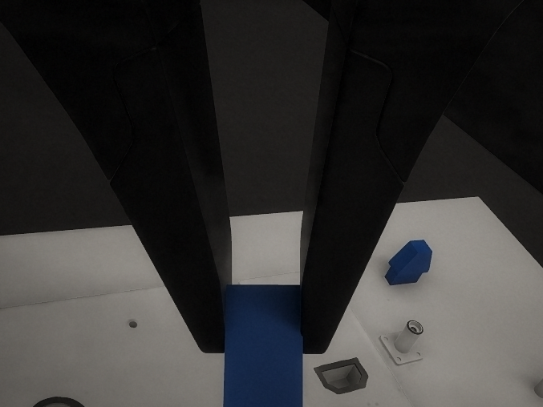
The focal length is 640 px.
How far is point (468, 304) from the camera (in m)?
0.357
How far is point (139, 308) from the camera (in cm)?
27.1
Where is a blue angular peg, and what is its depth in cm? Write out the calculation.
Position in the image: (412, 252)
Endpoints: (389, 283), (429, 246)
Size in the image = sqrt((429 - 389)**2 + (283 - 246)**2) = 54 px
True size ~ 3.0 cm
Depth = focal length * true size / size in the image = 640 * 3.0 / 54 = 35.6 cm
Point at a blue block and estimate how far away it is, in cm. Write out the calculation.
Position in the image: (256, 330)
Endpoints: (224, 354), (302, 354)
Size in the image = 302 - 224 = 78 px
True size ~ 1.2 cm
Depth = focal length * true size / size in the image = 640 * 1.2 / 78 = 9.8 cm
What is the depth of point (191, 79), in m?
0.090
